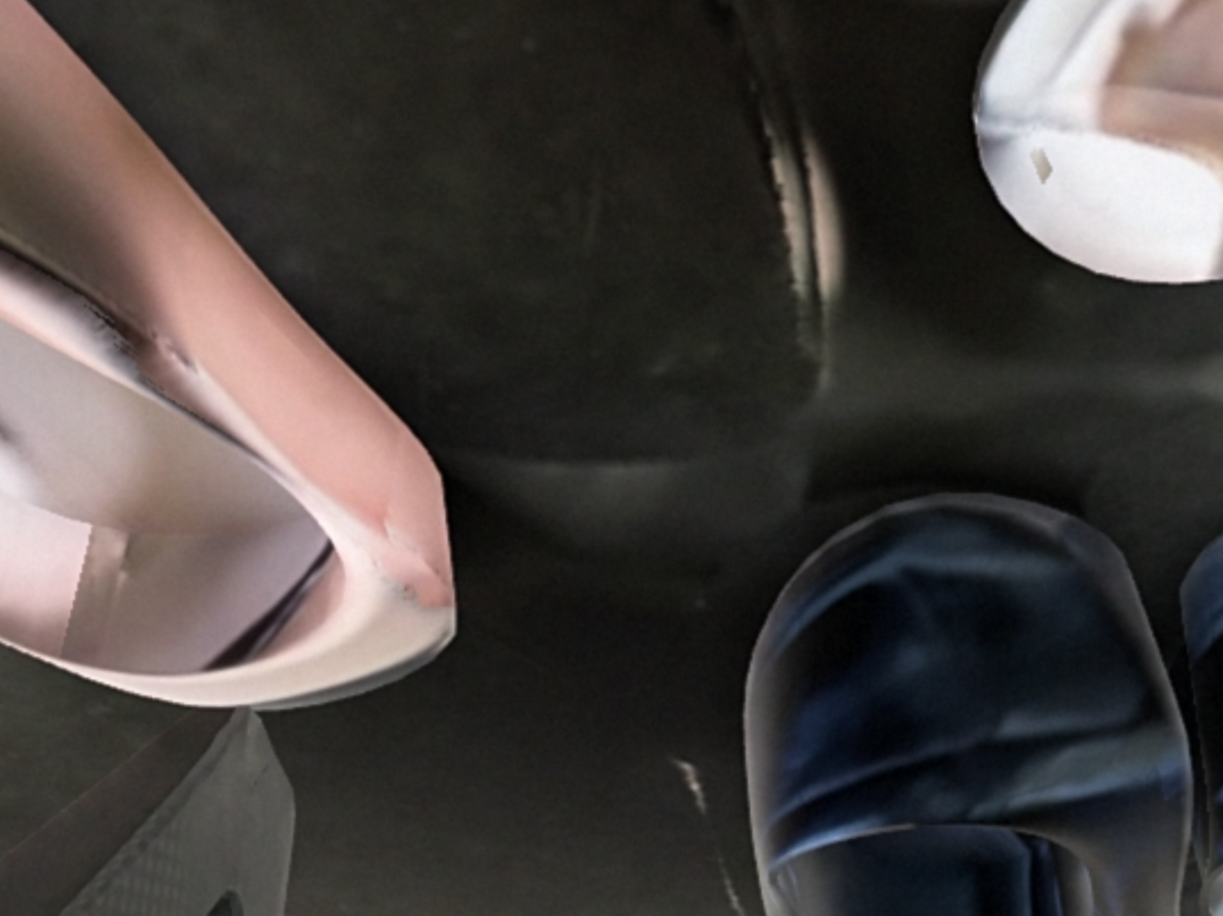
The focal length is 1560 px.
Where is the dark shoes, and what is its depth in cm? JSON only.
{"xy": [1033, 892], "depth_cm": 40.7}
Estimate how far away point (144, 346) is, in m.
0.22
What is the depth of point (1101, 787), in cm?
29.3
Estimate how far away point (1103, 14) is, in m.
0.22
